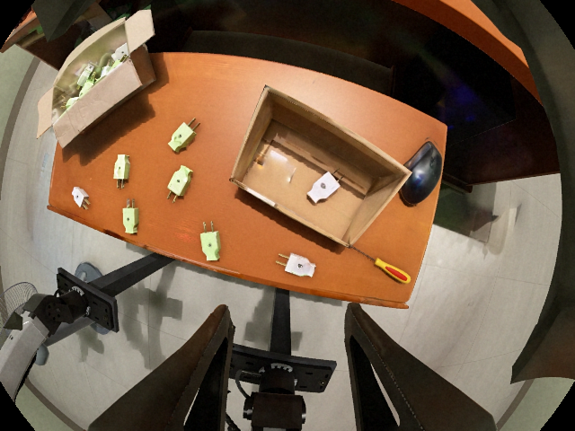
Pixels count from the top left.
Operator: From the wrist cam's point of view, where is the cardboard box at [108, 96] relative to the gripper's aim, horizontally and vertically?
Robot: 286 mm to the left and 135 mm up
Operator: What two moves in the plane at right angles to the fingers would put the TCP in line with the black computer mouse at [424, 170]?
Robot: 222 mm to the right and 1 mm up
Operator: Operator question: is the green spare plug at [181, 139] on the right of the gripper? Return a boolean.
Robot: False
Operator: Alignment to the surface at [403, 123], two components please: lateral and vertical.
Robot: 208 mm to the right and 66 mm up
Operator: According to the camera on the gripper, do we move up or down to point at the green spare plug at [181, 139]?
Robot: Up
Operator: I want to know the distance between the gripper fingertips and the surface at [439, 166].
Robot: 361 mm
